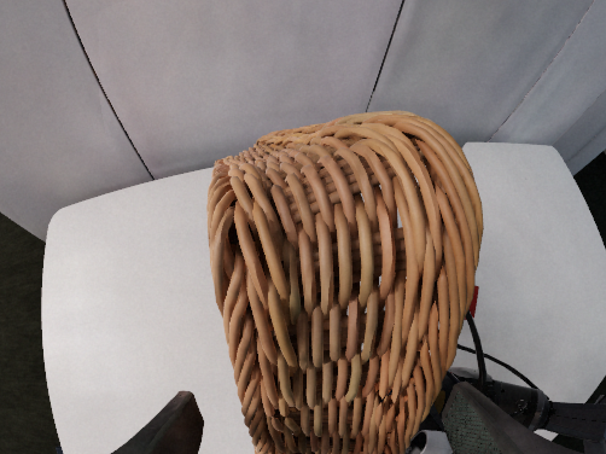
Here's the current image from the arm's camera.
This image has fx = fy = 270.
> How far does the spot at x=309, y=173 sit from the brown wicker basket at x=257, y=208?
1.7 centimeters
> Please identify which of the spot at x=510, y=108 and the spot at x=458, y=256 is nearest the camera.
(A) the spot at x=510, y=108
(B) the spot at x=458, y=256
(B)
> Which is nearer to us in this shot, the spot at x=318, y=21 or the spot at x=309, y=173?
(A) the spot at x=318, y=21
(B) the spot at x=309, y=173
(B)
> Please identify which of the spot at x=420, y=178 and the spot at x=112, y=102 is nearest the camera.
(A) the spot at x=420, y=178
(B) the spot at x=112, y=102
(A)
